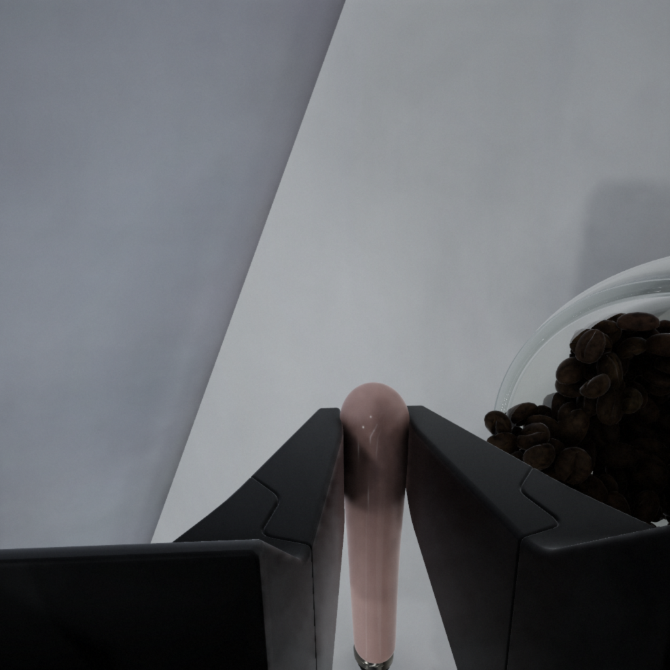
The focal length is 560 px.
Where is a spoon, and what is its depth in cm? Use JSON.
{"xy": [371, 461], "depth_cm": 9.5}
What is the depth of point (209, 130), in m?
0.299
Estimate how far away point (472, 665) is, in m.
0.073
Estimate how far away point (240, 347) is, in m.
0.394
